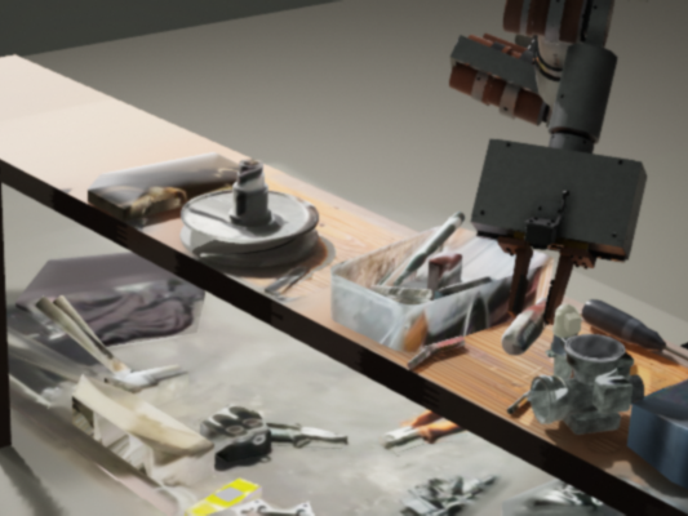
Prompt: distance camera the round steel pulley at pixel column 216, row 236
(Unit: m)
Response: That's 1.86 meters.

Prompt: distance camera the surface at column 356, row 258
(Unit: m)
Response: That's 1.76 meters.

Prompt: distance camera the beige elongated block at pixel column 156, row 453
(Unit: m)
Response: That's 2.59 meters.

Prompt: distance camera the surface at column 109, row 186
(Unit: m)
Response: That's 2.00 meters.

Prompt: distance camera the surface at column 124, row 186
(Unit: m)
Response: That's 1.99 meters.

Prompt: distance camera the surface at column 147, row 203
(Unit: m)
Response: That's 1.97 meters.

Prompt: camera to the surface at column 288, row 216 distance pls
(Unit: m)
Response: Looks like 1.93 meters.

